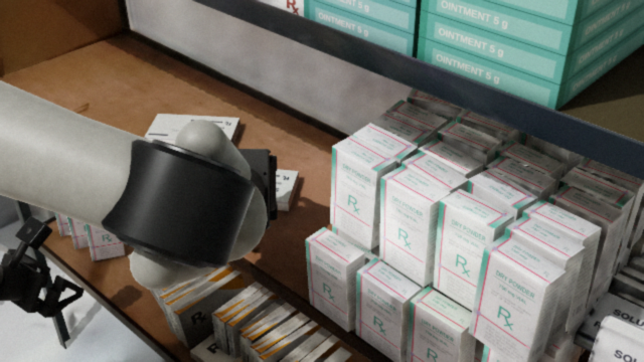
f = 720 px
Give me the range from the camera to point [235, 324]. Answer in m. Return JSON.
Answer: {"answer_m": 1.23}
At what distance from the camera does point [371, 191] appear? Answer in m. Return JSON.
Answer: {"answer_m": 0.77}
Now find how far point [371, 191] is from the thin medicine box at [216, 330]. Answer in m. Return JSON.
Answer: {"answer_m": 0.60}
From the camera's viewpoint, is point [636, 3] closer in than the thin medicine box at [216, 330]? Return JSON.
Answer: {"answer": true}
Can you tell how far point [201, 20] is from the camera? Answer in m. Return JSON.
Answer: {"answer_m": 1.37}
